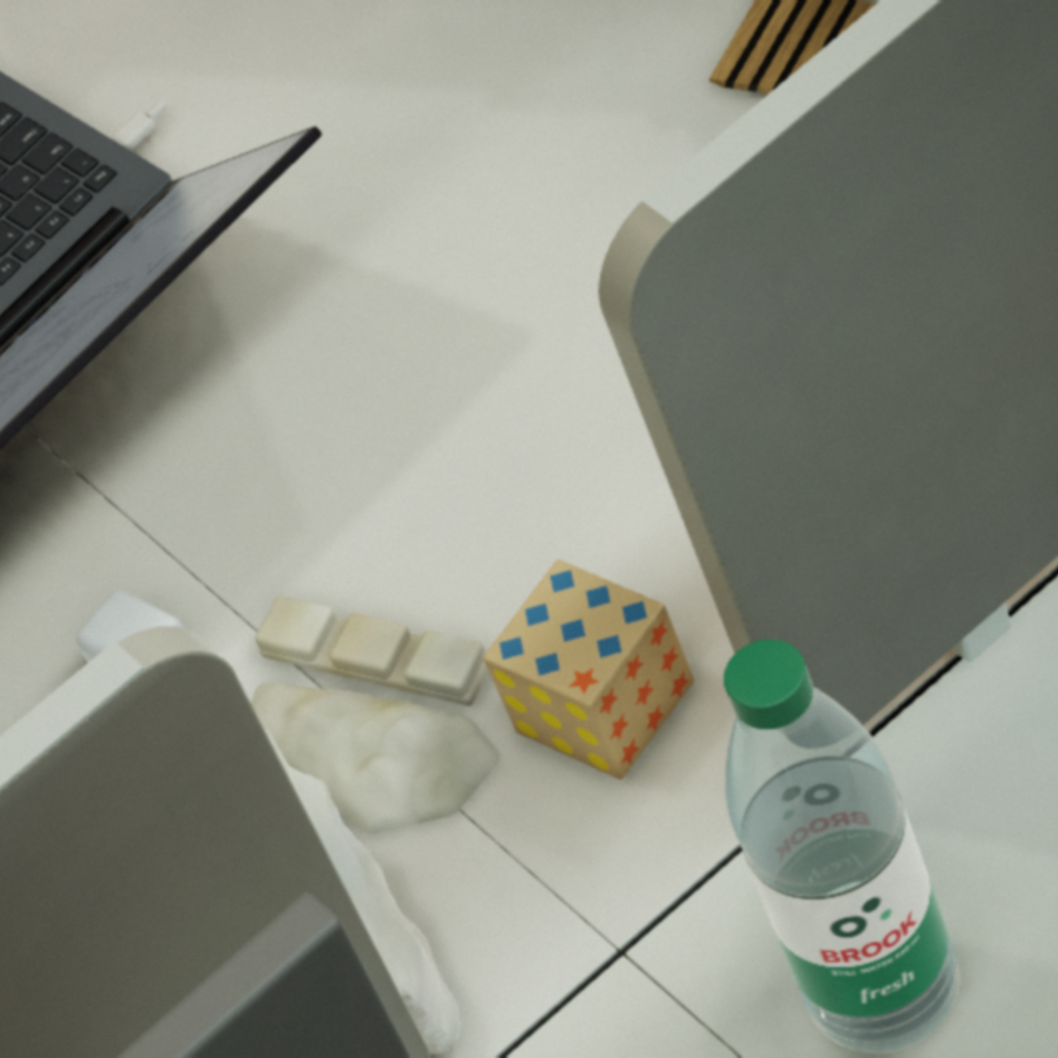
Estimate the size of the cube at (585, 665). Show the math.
True size ≈ 7.7 cm
Endpoints: (515, 614), (663, 722)
Apparent size = sqrt((663 - 515)^2 + (722 - 614)^2) = 183 px
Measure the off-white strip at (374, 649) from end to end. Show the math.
True size ≈ 10.5 cm
Endpoints: (261, 623), (486, 676)
Apparent size = sqrt((486 - 261)^2 + (676 - 623)^2) = 231 px
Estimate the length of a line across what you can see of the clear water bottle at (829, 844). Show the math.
True size ≈ 6.2 cm
Endpoints: (752, 874), (907, 816)
Apparent size = sqrt((907 - 752)^2 + (874 - 816)^2) = 165 px
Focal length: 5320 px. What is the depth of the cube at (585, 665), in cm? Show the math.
Depth = focal length * true size / apparent size = 5320 * 7.7 / 183 = 223.8 cm
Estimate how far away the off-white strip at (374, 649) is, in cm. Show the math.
Depth = focal length * true size / apparent size = 5320 * 10.5 / 231 = 241.8 cm
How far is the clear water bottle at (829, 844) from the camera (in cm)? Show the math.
Depth = focal length * true size / apparent size = 5320 * 6.2 / 165 = 199.9 cm
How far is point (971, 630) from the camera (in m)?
2.18
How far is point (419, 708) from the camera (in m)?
2.26
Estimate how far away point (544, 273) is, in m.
2.39
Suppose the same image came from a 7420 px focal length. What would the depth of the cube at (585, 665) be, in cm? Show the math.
Depth = focal length * true size / apparent size = 7420 * 7.7 / 183 = 312.2 cm
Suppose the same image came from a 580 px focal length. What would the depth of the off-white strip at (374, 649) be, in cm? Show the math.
Depth = focal length * true size / apparent size = 580 * 10.5 / 231 = 26.4 cm
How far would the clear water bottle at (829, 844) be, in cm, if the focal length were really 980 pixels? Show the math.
Depth = focal length * true size / apparent size = 980 * 6.2 / 165 = 36.8 cm
